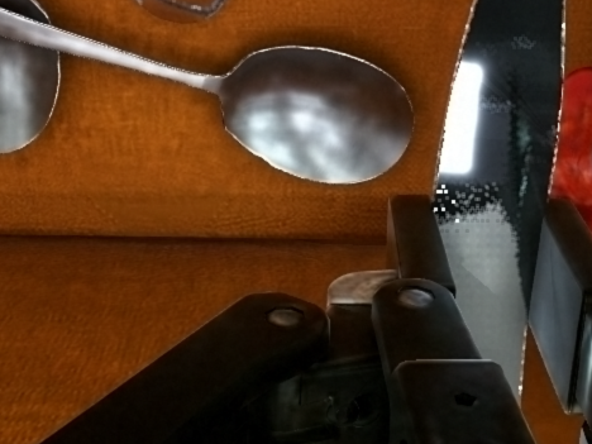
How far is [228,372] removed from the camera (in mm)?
109

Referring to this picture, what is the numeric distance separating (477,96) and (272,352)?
62 mm

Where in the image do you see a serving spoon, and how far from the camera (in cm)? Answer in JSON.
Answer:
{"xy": [318, 105], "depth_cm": 38.4}

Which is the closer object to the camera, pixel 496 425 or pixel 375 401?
pixel 496 425

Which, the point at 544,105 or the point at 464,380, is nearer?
the point at 464,380

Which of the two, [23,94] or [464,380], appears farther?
[23,94]

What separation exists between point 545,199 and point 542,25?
3.0cm

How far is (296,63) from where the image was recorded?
368 mm

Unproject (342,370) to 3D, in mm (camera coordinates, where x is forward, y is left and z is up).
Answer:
(123, -6, -20)

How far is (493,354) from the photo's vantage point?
0.17 m

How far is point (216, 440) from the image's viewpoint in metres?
0.11

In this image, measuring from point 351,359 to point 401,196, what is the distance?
0.167 ft

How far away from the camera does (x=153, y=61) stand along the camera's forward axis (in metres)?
0.36

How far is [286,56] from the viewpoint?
14.29 inches

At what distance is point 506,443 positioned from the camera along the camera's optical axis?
0.300ft

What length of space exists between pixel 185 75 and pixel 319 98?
5.8 cm

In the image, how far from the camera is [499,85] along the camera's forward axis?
0.491 feet

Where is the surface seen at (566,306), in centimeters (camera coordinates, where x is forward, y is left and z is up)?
(14.3, -4.2, -1.3)
